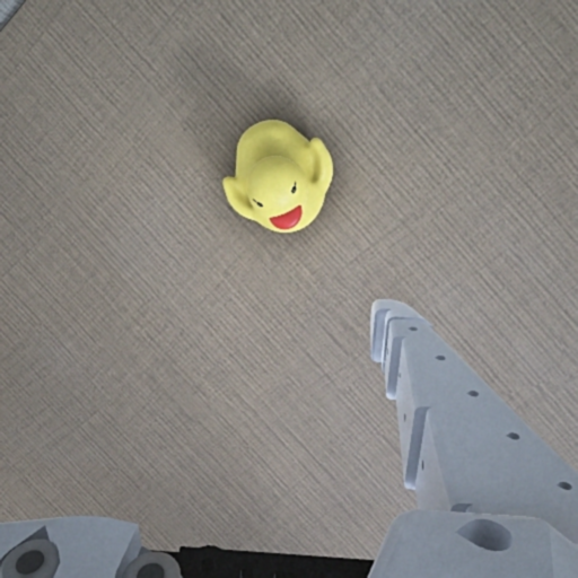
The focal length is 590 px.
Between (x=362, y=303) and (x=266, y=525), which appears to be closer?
(x=362, y=303)

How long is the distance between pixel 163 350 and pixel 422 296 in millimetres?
92

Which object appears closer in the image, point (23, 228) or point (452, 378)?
point (452, 378)

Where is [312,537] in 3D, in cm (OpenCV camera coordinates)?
(0.9, 9.2, 21.7)

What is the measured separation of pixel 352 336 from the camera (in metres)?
0.20

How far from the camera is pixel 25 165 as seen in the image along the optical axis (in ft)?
0.67

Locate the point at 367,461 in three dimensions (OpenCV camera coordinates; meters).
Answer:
(0.028, 0.061, 0.208)

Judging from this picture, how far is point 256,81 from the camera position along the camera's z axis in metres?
0.19

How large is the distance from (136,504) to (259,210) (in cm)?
12.7

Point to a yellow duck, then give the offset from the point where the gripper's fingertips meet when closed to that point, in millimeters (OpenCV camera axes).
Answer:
[297, 169], offset (-2, -38, 44)

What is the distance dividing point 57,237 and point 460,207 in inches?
5.39

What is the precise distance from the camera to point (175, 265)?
7.98 inches

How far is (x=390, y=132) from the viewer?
0.604 ft

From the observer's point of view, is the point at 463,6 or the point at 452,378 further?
the point at 463,6

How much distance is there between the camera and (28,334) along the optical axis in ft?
0.71

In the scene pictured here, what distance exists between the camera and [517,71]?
0.18 metres

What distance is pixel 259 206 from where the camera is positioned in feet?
0.55

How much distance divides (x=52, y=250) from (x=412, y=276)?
125 mm
